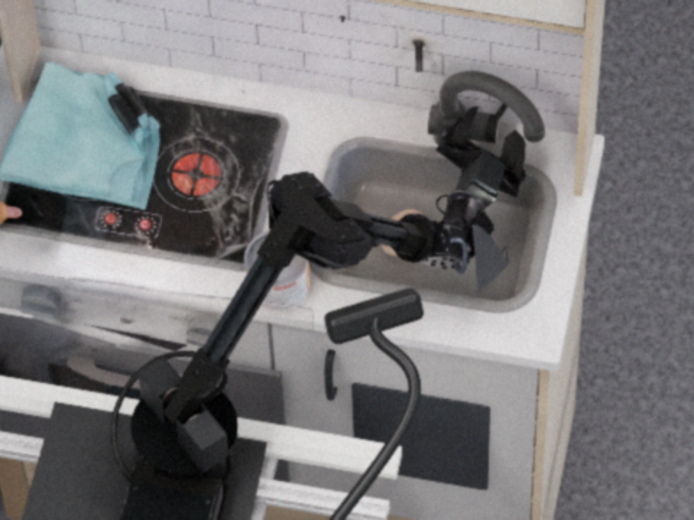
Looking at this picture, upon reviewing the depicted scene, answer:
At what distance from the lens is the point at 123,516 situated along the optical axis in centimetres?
338.2

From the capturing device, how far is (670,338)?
4240mm

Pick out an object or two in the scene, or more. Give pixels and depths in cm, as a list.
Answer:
- oven knob (36, 306): 360.7 cm
- turquoise folded cloth (100, 116): 363.7 cm

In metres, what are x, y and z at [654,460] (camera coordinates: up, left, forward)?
(-0.242, -0.372, 4.158)

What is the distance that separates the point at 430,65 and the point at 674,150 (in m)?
0.861

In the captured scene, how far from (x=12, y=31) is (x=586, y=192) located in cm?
62.2

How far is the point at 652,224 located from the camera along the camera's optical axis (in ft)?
14.181

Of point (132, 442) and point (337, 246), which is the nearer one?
point (337, 246)

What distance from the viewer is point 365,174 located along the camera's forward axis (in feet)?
12.042

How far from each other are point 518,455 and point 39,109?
0.636 m

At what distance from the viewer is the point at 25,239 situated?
3.589 m

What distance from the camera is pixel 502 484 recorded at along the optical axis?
3.781 m

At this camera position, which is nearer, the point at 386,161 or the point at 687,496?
the point at 386,161

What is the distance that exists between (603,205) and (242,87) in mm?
800

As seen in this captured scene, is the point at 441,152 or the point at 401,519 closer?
the point at 441,152

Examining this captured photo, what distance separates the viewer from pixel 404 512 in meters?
3.894

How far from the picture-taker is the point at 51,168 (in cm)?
361.1

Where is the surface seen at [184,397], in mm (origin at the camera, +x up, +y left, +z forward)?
(-134, 158, 3342)
